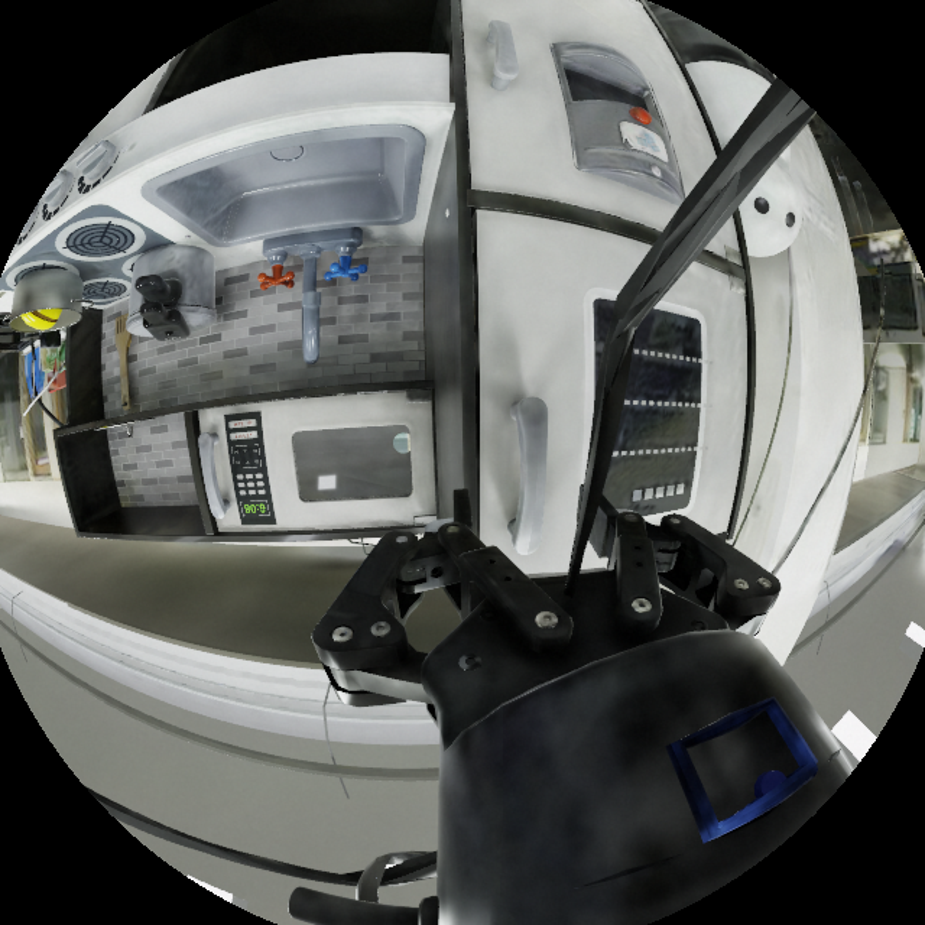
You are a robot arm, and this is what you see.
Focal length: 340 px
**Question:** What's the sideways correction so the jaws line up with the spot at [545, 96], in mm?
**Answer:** Right: 37 millimeters

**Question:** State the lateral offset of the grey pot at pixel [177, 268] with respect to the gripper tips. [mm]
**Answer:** Left: 360 millimeters

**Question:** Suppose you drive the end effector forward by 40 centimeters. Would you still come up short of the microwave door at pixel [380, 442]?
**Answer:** No

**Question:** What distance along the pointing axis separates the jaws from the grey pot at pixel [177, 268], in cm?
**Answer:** 15.5 centimeters

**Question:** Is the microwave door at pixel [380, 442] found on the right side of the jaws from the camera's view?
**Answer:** No

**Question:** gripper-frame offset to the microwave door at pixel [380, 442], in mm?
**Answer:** Left: 118 millimeters / down: 21 millimeters / forward: 194 millimeters

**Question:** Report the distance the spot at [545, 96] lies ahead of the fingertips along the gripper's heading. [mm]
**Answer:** 85 millimeters

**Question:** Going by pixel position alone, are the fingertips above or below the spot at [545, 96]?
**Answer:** Below

